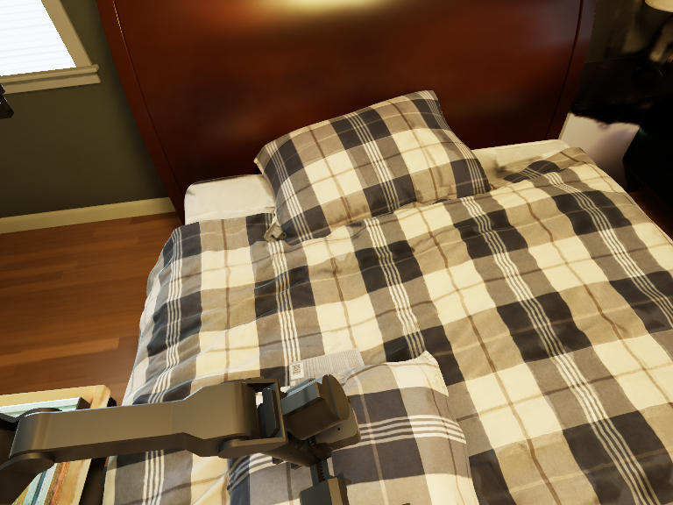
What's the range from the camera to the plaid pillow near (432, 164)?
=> 1.34 meters.
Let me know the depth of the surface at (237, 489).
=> 0.74 meters.
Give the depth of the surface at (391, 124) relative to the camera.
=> 1.38 meters.
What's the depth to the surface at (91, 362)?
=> 1.75 meters.
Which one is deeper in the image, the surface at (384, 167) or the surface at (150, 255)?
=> The surface at (150, 255).
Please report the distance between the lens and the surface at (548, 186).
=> 1.28 meters.
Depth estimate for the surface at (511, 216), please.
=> 1.20 meters.
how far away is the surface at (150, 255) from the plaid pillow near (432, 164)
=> 1.54 meters.
